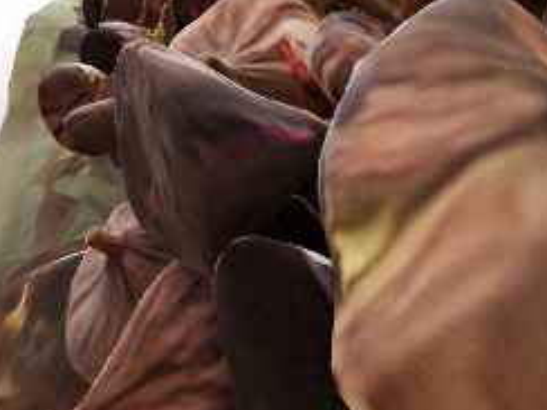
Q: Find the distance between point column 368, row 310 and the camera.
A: The image puts point column 368, row 310 at a depth of 94 mm.
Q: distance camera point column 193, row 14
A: Point column 193, row 14 appears at a camera distance of 262 mm.
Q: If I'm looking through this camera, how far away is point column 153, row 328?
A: Point column 153, row 328 has a depth from the camera of 180 mm.
